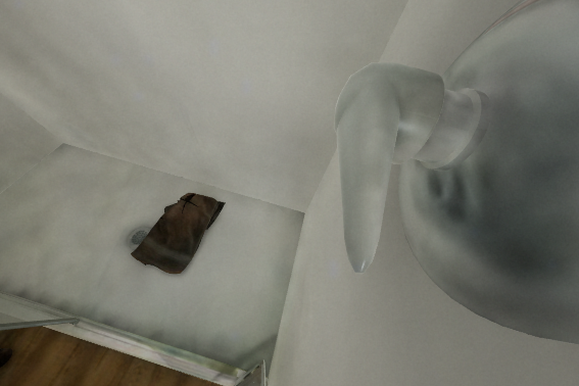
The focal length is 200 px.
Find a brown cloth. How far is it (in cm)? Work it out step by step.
Pixel: (191, 213)
Endpoints: (161, 216), (199, 244)
Span in the image = sqrt((199 - 161)**2 + (244 - 216)**2) = 47 px
Physical span ~ 22.8 cm
Depth = focal length * physical span / span in the image = 200 * 22.8 / 47 = 97.0 cm
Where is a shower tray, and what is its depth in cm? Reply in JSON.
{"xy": [89, 258], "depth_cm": 91.3}
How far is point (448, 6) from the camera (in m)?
0.20
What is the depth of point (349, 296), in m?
0.24
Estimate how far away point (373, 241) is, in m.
0.06
